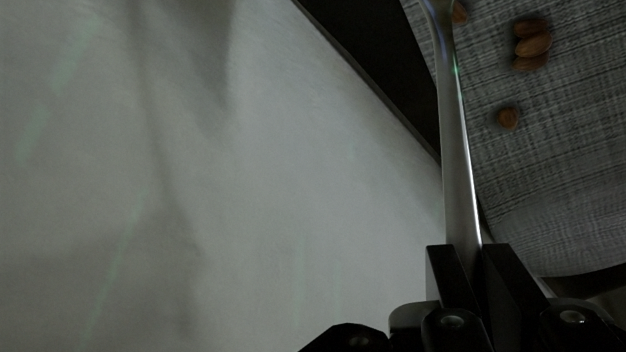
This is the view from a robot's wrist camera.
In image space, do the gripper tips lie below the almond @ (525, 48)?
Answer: yes
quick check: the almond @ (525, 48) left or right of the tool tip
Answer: right
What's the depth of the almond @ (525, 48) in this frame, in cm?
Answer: 38.1 centimeters
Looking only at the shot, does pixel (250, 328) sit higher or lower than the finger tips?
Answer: lower
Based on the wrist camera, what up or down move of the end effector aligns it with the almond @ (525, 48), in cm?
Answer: up 3.8 centimeters
